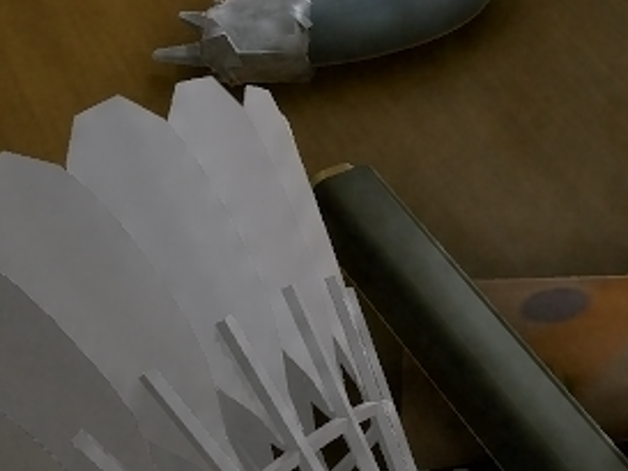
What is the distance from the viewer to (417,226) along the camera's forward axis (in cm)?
15.2

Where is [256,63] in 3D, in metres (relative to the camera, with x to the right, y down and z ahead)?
(-0.011, -0.034, 0.194)

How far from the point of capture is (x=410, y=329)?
145 millimetres

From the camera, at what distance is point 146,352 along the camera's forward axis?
0.101m

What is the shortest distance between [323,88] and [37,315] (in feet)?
0.370

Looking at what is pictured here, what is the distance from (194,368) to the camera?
10.2 cm

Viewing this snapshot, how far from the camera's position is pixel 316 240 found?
0.389ft

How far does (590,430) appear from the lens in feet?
0.434

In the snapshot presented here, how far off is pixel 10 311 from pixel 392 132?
0.352 ft

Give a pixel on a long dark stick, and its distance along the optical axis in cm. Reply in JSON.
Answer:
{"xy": [369, 230], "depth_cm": 15.0}

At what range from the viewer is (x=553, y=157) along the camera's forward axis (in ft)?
0.617

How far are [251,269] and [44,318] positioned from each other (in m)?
0.021

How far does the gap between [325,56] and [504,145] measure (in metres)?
0.040

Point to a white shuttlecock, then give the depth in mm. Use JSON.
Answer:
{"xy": [166, 384], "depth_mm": 100}

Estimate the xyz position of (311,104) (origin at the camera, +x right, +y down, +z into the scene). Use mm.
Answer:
(0, -26, 199)

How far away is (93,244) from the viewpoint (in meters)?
0.101
